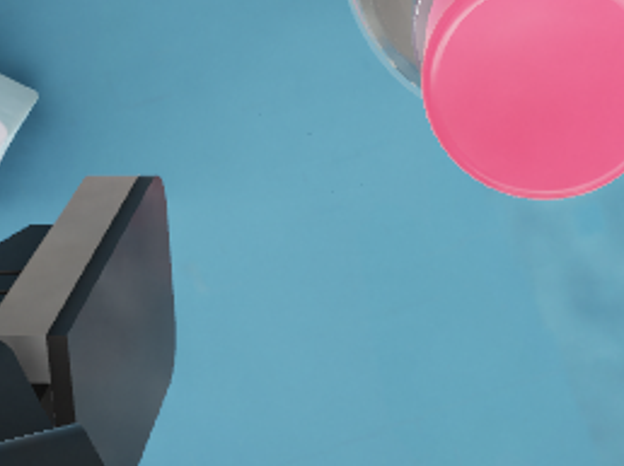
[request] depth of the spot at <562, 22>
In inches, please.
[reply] 7.1 inches
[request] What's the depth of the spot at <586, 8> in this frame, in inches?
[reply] 7.1 inches
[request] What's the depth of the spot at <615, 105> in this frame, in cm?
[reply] 18.5 centimetres
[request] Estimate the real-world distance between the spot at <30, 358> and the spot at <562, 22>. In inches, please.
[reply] 3.3 inches
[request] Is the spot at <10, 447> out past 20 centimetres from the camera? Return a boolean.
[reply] false
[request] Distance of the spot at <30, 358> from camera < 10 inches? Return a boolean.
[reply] true
